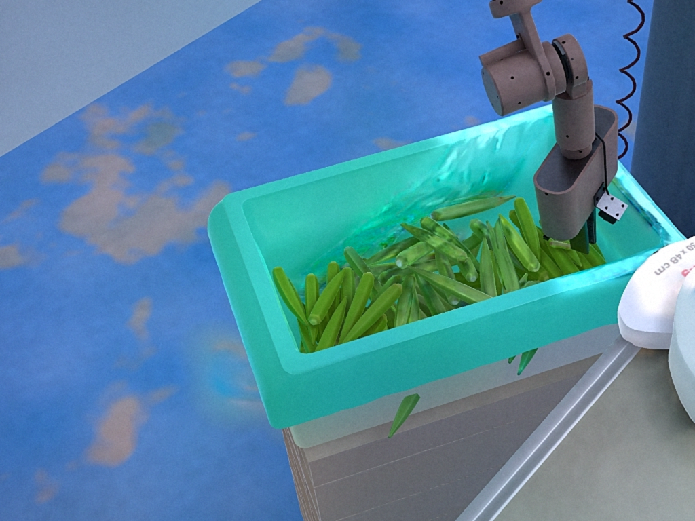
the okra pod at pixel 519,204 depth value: 5 ft
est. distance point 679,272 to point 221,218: 2 ft
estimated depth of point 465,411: 4 ft
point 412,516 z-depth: 5 ft
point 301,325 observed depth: 4 ft
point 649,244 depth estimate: 4 ft
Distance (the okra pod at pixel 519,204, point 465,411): 1 ft
